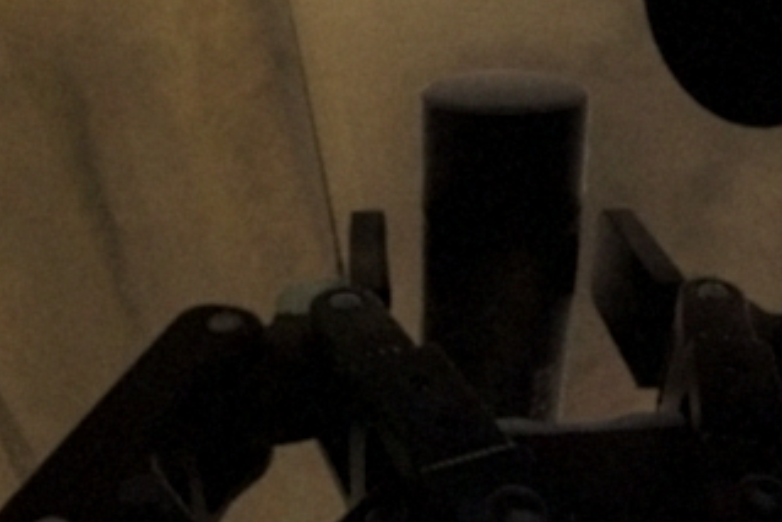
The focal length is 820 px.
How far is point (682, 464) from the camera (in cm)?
9.0
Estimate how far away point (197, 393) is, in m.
0.106
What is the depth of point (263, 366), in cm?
11.9
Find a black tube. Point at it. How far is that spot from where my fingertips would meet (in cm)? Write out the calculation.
Where the fingertips would meet: pixel (488, 251), depth ≈ 17.3 cm
Black tube: pixel (491, 214), depth ≈ 14.5 cm
Forward = object depth - fingertip depth = 14.5 - 17.3 = -2.8 cm
Right of the fingertips ≈ -0.5 cm
Down from the fingertips ≈ -0.7 cm
Total distance = sqrt(forward^2 + right^2 + down^2) = sqrt((-2.8)^2 + (-0.5)^2 + (-0.7)^2) = 2.9 cm
